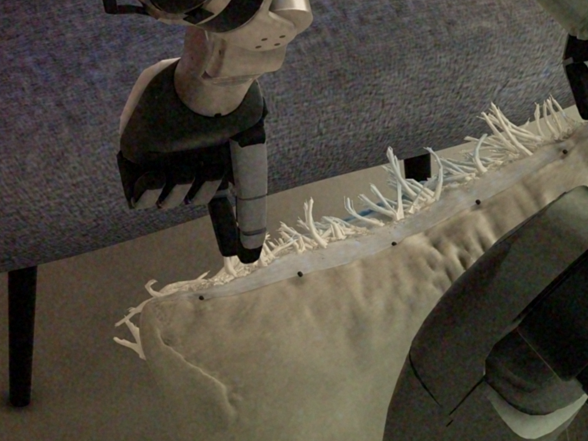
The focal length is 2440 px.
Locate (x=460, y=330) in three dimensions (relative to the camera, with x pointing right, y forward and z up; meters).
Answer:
(0.095, 1.402, -0.063)

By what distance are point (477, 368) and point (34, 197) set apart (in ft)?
1.789

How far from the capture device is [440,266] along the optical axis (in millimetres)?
1810

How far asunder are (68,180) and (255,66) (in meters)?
0.326

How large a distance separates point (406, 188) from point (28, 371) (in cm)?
47.6

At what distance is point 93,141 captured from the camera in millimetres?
1852

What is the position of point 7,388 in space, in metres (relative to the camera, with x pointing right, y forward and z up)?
(-0.261, 2.223, -0.153)

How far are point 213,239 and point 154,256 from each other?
63 millimetres

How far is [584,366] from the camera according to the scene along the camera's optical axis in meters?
1.350

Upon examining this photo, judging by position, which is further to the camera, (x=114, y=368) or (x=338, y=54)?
(x=114, y=368)

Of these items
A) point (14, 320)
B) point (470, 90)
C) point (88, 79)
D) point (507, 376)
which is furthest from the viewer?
point (14, 320)

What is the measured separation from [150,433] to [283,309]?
0.452 meters

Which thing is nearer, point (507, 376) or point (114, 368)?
point (507, 376)

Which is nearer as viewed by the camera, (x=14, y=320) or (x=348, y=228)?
(x=348, y=228)

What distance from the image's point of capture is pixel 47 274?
7.684 ft

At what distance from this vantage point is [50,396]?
2.217 metres

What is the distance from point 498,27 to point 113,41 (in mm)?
321

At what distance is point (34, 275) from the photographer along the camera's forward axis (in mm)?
2121

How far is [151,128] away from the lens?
5.448 ft

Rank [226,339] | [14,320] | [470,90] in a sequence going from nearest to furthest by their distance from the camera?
[226,339]
[470,90]
[14,320]

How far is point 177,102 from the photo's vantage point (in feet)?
5.396

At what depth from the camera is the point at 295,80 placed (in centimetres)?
191.4

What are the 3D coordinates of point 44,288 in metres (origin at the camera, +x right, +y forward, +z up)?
(-0.238, 2.327, -0.065)
